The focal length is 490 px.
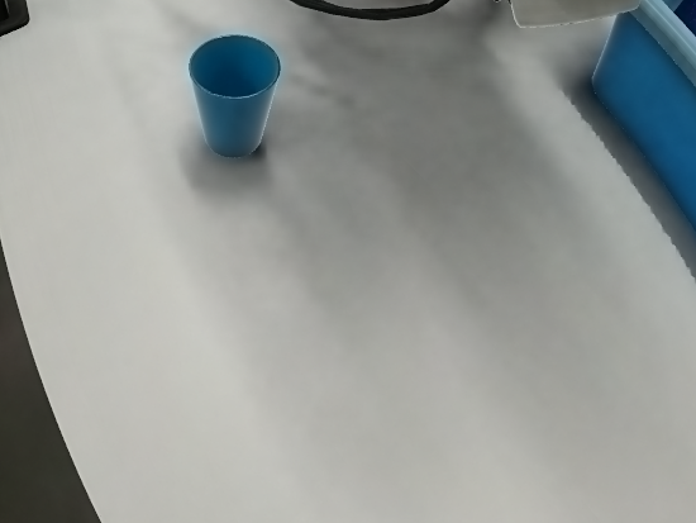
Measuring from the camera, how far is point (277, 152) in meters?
0.248

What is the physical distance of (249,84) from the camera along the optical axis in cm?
23.0

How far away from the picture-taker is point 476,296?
0.241 meters

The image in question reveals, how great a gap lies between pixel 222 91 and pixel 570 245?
0.700 ft

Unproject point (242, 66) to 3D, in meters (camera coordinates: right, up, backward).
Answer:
(-0.051, 0.095, -0.221)

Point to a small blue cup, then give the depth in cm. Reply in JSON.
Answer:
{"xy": [222, 77], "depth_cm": 22.4}

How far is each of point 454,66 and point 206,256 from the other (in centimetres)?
20.7

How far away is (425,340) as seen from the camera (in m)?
0.227

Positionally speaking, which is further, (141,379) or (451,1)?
(451,1)

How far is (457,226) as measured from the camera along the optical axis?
0.254 meters

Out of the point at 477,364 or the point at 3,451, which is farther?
the point at 3,451

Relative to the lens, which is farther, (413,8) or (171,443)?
(413,8)

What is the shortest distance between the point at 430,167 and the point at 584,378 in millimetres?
143

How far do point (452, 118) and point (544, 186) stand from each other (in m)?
0.071

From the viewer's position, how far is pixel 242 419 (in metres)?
0.195

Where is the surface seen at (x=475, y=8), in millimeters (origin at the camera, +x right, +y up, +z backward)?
(106, 195, -338)

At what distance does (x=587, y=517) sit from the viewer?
0.209 metres

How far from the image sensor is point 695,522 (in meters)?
0.218
